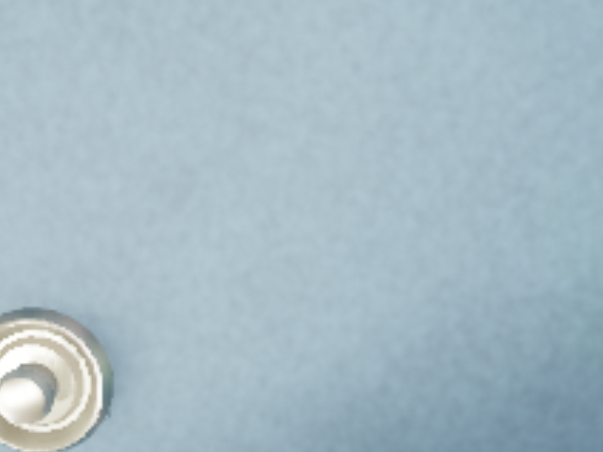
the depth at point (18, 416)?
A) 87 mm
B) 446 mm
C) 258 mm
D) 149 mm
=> A) 87 mm
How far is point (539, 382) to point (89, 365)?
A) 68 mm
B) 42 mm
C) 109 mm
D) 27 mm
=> D) 27 mm
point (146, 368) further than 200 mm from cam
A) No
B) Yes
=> A) No
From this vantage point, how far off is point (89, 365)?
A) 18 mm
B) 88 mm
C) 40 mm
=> B) 88 mm
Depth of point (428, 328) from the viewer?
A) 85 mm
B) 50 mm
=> A) 85 mm
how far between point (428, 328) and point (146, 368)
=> 17 mm
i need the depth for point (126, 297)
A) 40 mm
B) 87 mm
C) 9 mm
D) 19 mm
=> B) 87 mm
